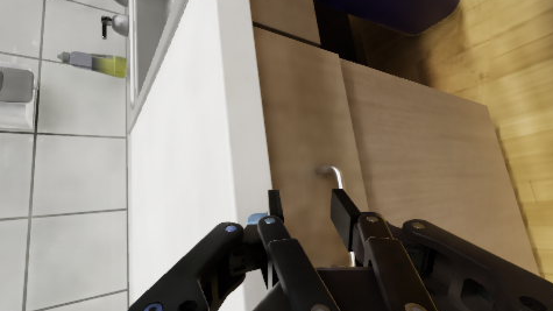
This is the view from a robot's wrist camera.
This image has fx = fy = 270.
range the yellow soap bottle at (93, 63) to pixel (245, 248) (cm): 79.0
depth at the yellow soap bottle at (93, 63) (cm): 67.8
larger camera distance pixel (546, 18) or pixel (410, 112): pixel (546, 18)
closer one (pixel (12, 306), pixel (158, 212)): pixel (158, 212)
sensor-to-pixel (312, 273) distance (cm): 8.5
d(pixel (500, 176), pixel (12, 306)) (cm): 111.2
